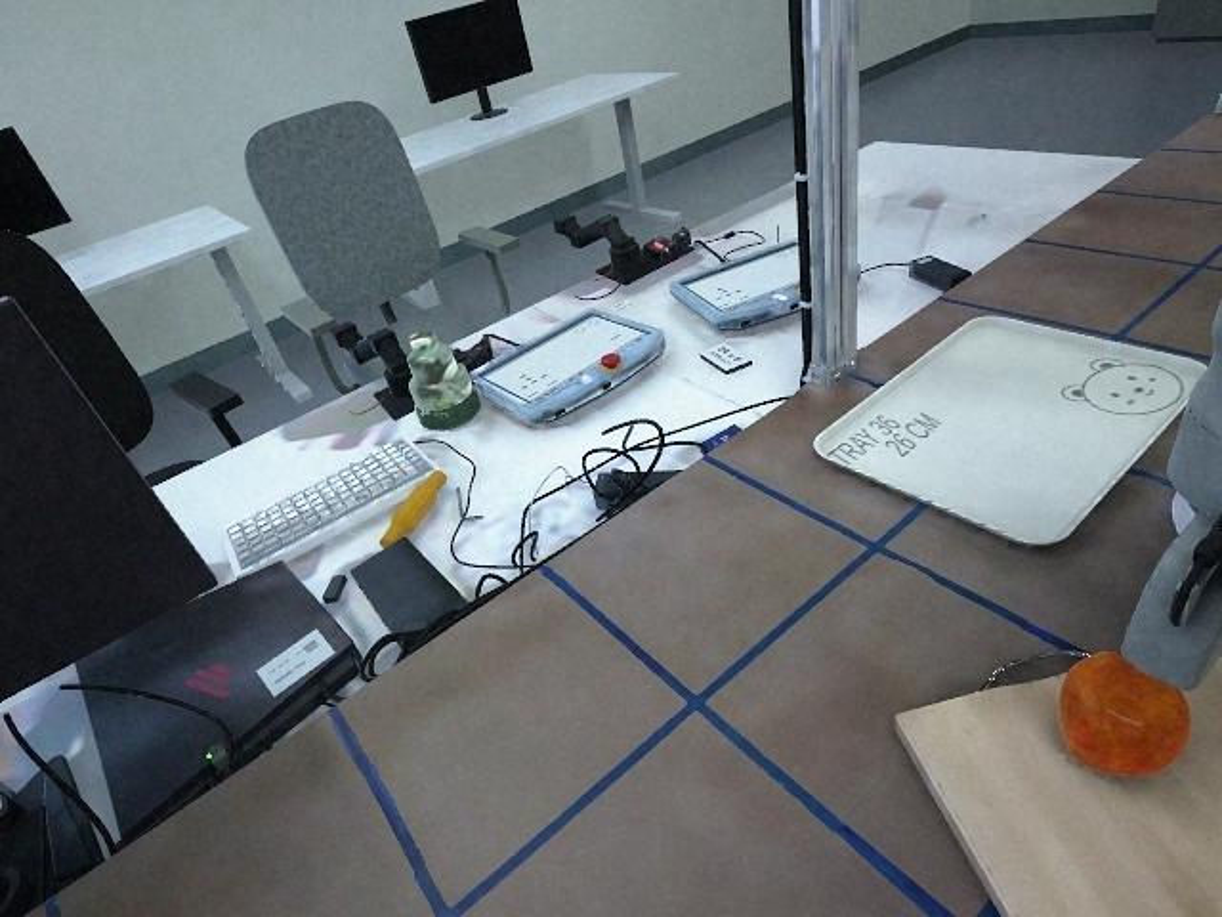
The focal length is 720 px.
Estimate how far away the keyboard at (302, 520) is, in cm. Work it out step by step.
True size ≈ 30.0 cm
Edge pixels: (229, 557), (427, 458)
Size in pixels = √((427 − 229)² + (557 − 458)²) = 221 px
Distance = focal length × true size ÷ size in pixels = 720 × 30.0 ÷ 221 = 97.7 cm
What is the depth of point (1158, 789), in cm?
46.5
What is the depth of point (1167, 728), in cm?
43.7
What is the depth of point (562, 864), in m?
0.516
